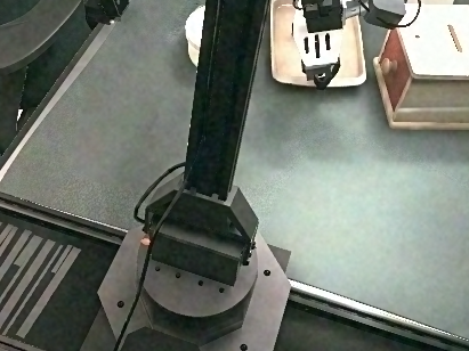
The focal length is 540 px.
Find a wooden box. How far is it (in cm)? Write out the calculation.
Location: (458, 91)
Edge pixels: (447, 4), (447, 129)
Apparent size = 129 - 4 = 125 px
True size ≈ 18.5 cm
Distance = focal length · true size / apparent size = 540 · 18.5 / 125 = 79.9 cm
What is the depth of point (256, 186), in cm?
74.1
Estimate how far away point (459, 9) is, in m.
0.795
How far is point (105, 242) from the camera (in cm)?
66.9
